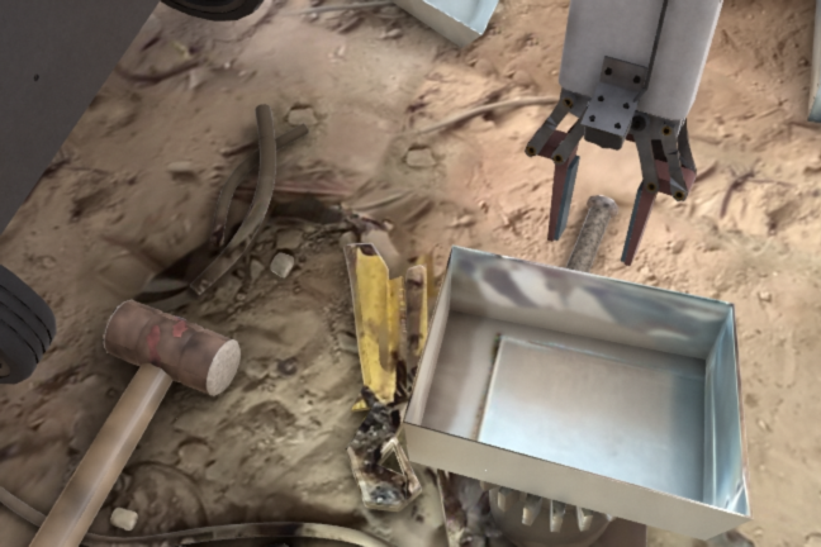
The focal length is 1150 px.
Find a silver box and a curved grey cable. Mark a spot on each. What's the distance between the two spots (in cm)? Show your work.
Silver box: at (535, 347), depth ~ 68.6 cm
Curved grey cable: at (228, 194), depth ~ 94.3 cm
Difference across the image ~ 26.3 cm
Depth difference = 94.3 - 68.6 = 25.7 cm
Distance = sqrt(difference across the image**2 + depth difference**2) = sqrt(26.3**2 + 25.7**2) = 36.8 cm
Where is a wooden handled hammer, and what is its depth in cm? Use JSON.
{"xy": [203, 367], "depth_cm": 83.0}
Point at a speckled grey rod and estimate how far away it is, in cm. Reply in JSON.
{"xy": [596, 222], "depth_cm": 90.5}
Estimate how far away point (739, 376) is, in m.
0.601
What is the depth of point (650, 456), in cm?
64.9
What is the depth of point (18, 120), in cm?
67.4
